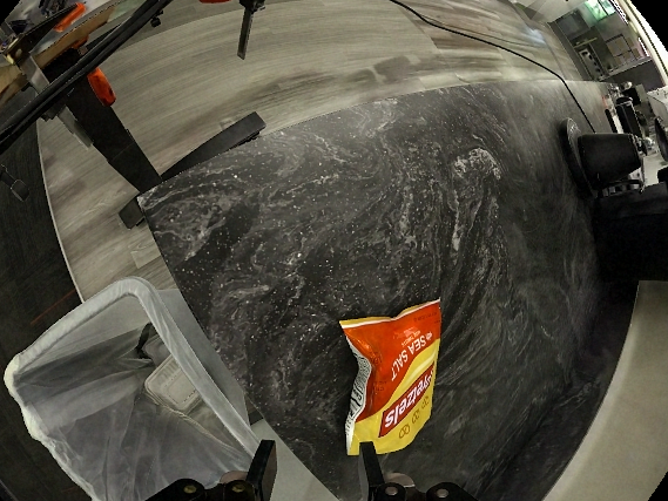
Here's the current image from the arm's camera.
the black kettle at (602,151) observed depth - 36.0 cm
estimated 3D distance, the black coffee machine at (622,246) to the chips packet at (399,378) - 67.4 cm
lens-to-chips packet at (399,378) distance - 19.8 cm
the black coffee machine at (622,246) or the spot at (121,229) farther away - the spot at (121,229)
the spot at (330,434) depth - 21.4 cm
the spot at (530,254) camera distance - 33.4 cm
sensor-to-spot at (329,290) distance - 22.5 cm
